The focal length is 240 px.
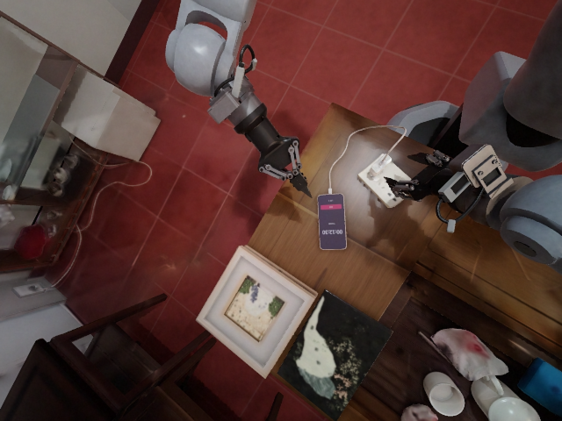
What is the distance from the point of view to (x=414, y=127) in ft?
3.338

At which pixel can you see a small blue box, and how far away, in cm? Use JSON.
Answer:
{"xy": [550, 380], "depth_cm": 54.8}

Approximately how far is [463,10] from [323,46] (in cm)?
74.0

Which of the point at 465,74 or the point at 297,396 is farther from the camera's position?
the point at 297,396

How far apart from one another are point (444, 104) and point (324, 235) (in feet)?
2.753

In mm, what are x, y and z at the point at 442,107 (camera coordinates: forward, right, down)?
(1003, 684, -438)

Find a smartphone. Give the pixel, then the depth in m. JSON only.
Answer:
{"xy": [336, 222], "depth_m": 0.671}

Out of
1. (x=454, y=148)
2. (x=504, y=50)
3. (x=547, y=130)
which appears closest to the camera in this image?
(x=547, y=130)

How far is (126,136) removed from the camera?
5.050 ft

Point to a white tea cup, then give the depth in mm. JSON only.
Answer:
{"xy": [436, 381], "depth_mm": 599}

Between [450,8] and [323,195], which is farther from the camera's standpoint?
[450,8]

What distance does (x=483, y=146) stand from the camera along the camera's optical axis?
0.290 m

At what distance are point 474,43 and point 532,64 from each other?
1356 millimetres

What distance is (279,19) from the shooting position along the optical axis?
4.971 ft

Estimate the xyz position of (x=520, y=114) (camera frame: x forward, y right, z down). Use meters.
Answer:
(0.404, 0.409, -0.165)

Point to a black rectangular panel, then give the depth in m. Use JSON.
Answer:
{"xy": [349, 344], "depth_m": 0.638}

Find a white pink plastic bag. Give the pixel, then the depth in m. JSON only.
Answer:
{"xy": [472, 363], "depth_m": 0.564}

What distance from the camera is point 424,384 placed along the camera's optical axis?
0.628 m

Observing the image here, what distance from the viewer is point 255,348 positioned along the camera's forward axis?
0.668m

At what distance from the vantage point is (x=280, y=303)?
2.162 feet

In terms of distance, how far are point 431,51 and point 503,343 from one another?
4.651 ft

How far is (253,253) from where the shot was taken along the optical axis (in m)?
0.686

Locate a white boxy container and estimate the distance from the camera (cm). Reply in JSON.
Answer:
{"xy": [86, 103], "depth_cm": 144.2}
